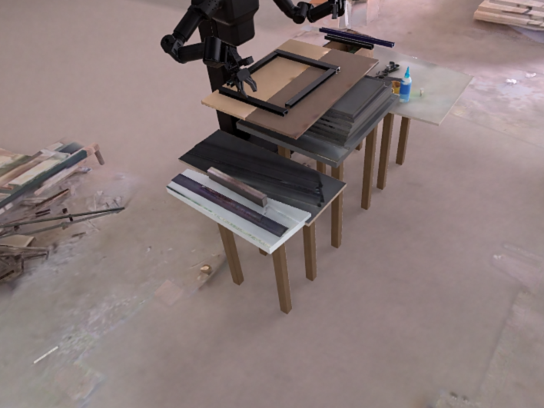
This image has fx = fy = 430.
Distance between the blue glue bottle located at (x=403, y=87) and the brown sheet located at (x=302, y=120) please
Give it in centimetres. Format: JSON Answer: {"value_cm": 75}
From where this photo was taken, how far away is the brown sheet located at (x=302, y=120)? Give it in centimetres. Format: JSON Answer: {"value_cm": 205}
From the camera's viewpoint, is the blue glue bottle located at (x=403, y=87) closer in than the dark grey tabletop located at (x=293, y=197)? Format: JSON Answer: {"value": false}
Out of the spot at (x=103, y=194) and the black profile located at (x=268, y=106), which one is the farther away? Format: JSON Answer: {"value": "spot at (x=103, y=194)"}
How far back from the lens is the long narrow bar located at (x=229, y=181)? Give it in centimetres. Format: JSON Answer: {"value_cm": 198}
what depth is the spot at (x=451, y=363) at
Give it in centimetres. Format: JSON Answer: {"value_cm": 213}
How much distance separates the camera from the spot at (x=400, y=323)? Give it in centimetres. Format: JSON Answer: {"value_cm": 231}
